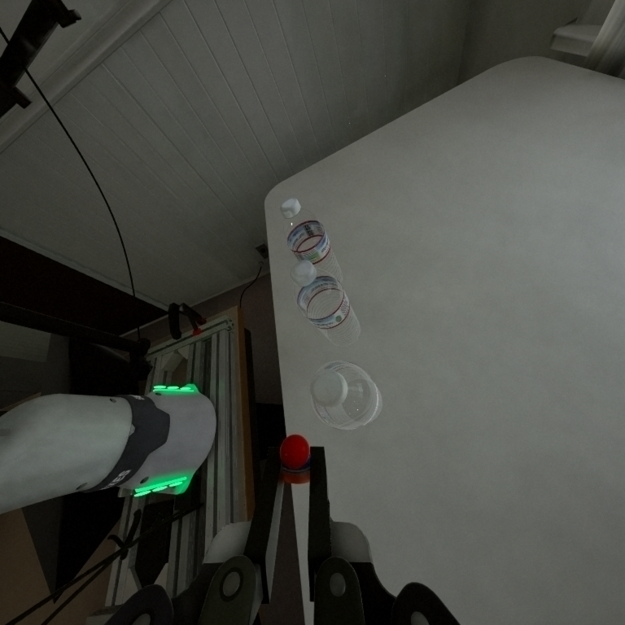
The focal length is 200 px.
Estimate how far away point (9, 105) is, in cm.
45.9
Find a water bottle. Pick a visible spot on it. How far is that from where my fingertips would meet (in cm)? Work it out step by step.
Where the fingertips would meet: pixel (297, 465), depth ≈ 9.8 cm
Water bottle: pixel (338, 322), depth ≈ 27.4 cm
Forward = object depth − fingertip depth = 27.4 − 9.8 = 17.6 cm
Right of the fingertips ≈ 4.2 cm
Down from the fingertips ≈ -6.0 cm
Straight-line distance = √(forward² + right² + down²) = √(17.6² + 4.2² + (-6.0)²) = 19.1 cm
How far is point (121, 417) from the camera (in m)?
0.275
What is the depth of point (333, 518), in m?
0.272
